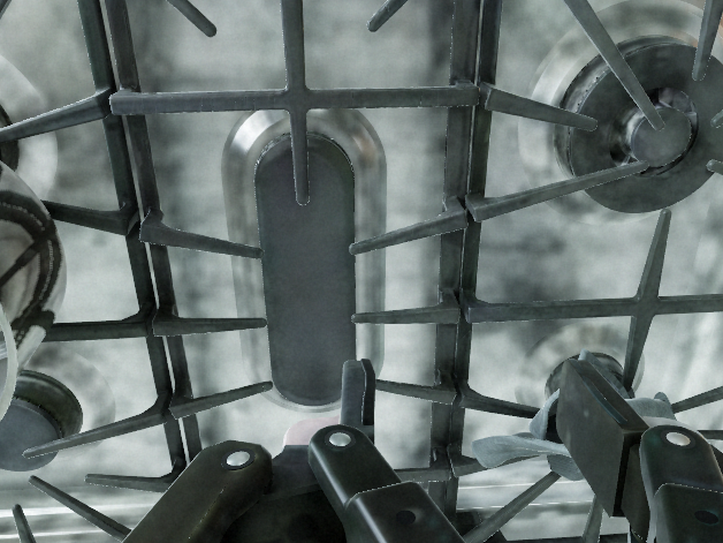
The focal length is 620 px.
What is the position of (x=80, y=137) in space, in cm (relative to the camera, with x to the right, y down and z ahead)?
(-19.5, -9.3, 43.0)

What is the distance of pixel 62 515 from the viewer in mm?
577

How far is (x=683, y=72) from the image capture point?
0.40 metres

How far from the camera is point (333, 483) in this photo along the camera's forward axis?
0.344ft

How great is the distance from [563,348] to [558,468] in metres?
0.10

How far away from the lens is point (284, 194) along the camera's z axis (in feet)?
1.43

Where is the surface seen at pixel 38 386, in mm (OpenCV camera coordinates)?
(-257, 92, 494)

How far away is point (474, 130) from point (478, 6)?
0.242 ft

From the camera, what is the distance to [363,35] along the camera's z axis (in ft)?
1.35

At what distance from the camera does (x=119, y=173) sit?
1.297ft

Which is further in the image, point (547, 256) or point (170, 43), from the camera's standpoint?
point (547, 256)

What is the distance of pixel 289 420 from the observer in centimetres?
55.7

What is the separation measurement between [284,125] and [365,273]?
0.13 m

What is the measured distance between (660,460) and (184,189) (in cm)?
39.8

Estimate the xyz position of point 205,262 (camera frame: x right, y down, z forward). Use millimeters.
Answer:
(-121, -7, 480)

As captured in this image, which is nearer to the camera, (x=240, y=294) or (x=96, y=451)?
(x=240, y=294)

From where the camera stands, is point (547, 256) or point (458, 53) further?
point (547, 256)

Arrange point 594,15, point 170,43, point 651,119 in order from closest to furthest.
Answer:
point 594,15, point 651,119, point 170,43

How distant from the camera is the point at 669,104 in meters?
0.42

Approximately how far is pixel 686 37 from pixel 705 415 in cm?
33.7

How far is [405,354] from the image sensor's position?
53.2cm

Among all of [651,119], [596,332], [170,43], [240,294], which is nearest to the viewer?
[651,119]

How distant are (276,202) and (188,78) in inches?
3.96
